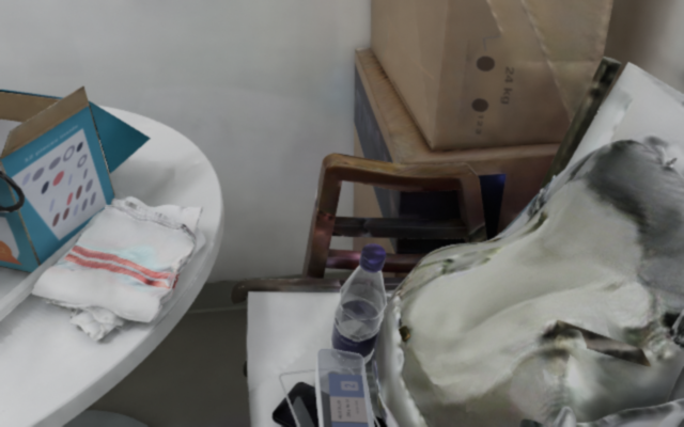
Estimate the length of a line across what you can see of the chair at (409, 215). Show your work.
Real span ≈ 27.0 cm
Edges: (312, 215), (484, 215)
Apparent span = 484 − 312 = 172 px
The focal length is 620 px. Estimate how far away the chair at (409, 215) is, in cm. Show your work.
Depth = focal length × real span ÷ apparent span = 620 × 27.0 ÷ 172 = 97.3 cm
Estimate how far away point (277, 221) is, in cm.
167.1
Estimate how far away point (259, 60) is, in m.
1.420
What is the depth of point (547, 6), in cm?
88.2
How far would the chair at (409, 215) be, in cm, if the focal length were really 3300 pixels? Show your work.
Depth = focal length × real span ÷ apparent span = 3300 × 27.0 ÷ 172 = 518.0 cm
